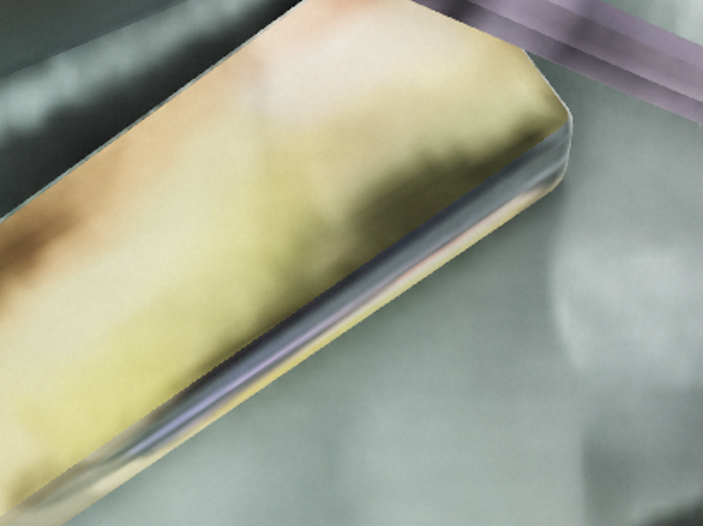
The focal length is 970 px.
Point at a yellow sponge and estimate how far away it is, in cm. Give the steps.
Location: (203, 307)
Endpoints: (131, 125), (298, 364)
Size in pixels = √((298 - 131)² + (364 - 125)²) = 292 px
Physical size ≈ 2.8 cm
Distance from the camera = focal length × physical size / size in pixels = 970 × 2.8 / 292 = 9.3 cm
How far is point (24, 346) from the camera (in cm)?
8.5
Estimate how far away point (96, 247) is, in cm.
8.5
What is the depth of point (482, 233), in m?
0.097
